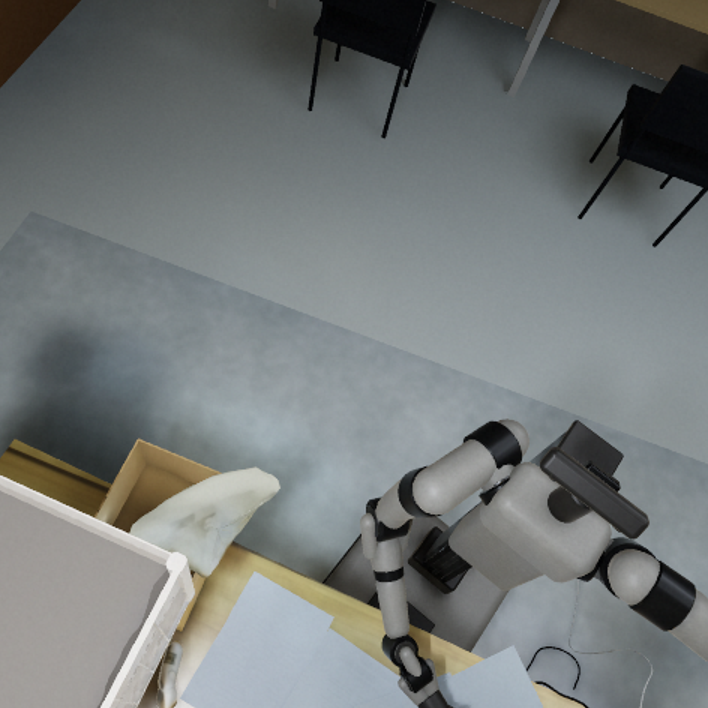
[INFO] the small bent whitish tube seen at (x=167, y=690) camera range (m): 1.4
[INFO] the white bag seen at (x=180, y=528) depth estimate (m): 1.4
[INFO] camera range to point (x=554, y=389) (m): 2.8
[INFO] point (x=440, y=465) depth (m): 1.2
[INFO] farther from viewpoint point (x=249, y=683) vs point (x=339, y=395): point (x=339, y=395)
[INFO] closest between the light blue-grey sheet seen at (x=348, y=687) and point (x=495, y=392): light blue-grey sheet seen at (x=348, y=687)
[INFO] closest between point (x=285, y=405) and point (x=209, y=662): point (x=209, y=662)
